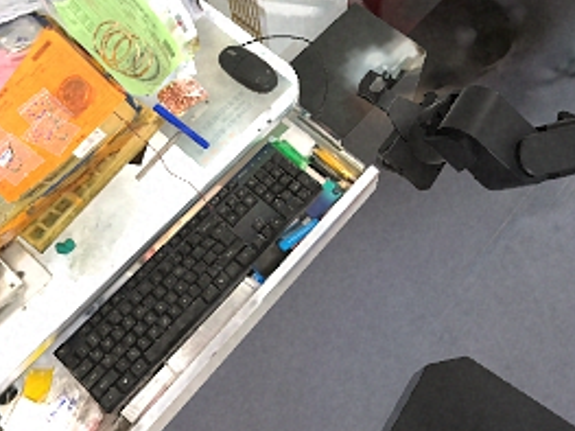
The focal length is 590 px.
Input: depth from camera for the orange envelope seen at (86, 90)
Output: 87.8 centimeters
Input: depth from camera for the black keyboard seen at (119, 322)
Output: 87.6 centimeters
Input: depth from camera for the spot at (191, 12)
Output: 94.9 centimeters
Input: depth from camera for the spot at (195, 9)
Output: 94.1 centimeters
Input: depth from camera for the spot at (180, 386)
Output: 83.3 centimeters
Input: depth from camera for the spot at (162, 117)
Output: 91.4 centimeters
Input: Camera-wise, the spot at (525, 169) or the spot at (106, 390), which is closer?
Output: the spot at (525, 169)
